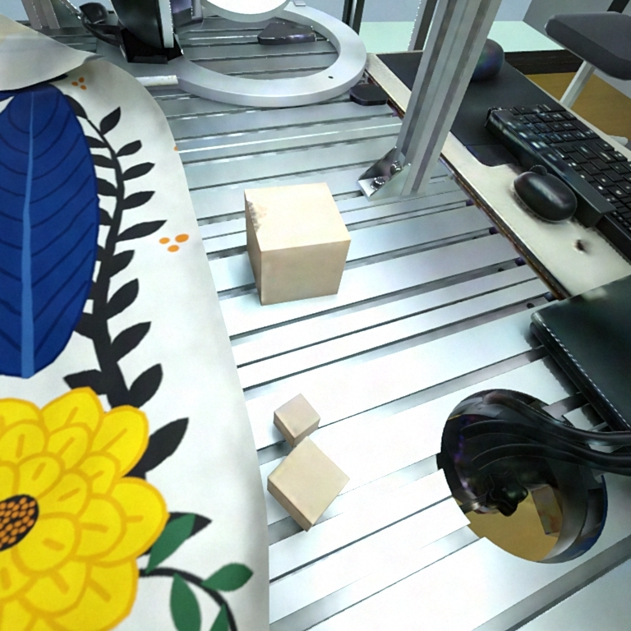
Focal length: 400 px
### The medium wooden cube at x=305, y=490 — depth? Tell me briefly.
Maybe 19.4 cm.

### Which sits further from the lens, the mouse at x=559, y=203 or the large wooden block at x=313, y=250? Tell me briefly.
The mouse, I'd say.

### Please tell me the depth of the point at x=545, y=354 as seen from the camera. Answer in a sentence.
The point at x=545, y=354 sits about 30.4 cm away.

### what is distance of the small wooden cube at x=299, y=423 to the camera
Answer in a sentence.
It's roughly 22.3 cm from the lens.

